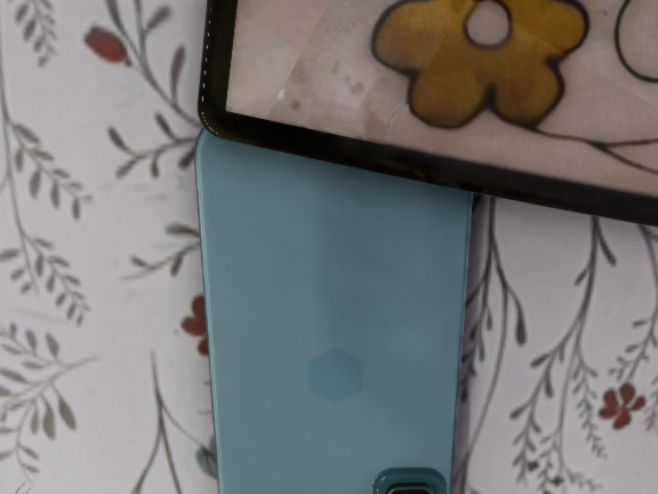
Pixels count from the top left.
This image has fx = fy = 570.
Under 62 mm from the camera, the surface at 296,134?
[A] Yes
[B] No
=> [B]
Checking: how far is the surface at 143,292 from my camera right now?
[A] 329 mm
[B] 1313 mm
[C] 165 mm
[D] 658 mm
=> [C]
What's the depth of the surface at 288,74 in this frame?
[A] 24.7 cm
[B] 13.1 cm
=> [B]
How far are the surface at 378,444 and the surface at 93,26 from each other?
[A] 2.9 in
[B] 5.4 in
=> [B]
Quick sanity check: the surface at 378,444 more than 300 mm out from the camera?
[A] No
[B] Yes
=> [A]
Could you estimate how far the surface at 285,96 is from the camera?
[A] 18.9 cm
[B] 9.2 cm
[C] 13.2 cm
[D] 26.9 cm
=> [C]
